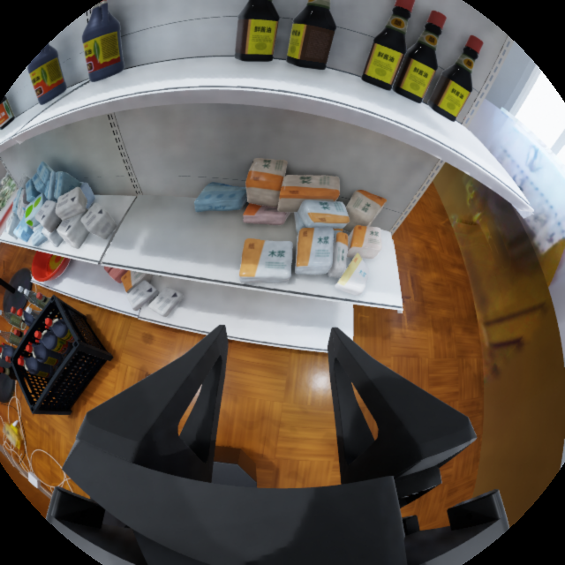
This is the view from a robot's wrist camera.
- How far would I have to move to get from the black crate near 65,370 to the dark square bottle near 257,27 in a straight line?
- Just about 116.3 cm.
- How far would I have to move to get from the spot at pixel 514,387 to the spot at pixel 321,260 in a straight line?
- Just about 135.4 cm.
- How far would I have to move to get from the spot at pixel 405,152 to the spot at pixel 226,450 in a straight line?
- Just about 108.4 cm.
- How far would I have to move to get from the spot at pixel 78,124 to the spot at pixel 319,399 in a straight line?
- Just about 133.8 cm.
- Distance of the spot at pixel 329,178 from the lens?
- It's 55.9 cm away.
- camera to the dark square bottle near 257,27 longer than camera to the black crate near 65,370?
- No
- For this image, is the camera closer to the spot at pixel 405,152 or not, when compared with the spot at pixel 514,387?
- Yes
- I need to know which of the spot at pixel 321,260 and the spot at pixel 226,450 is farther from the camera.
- The spot at pixel 226,450 lies farther out.
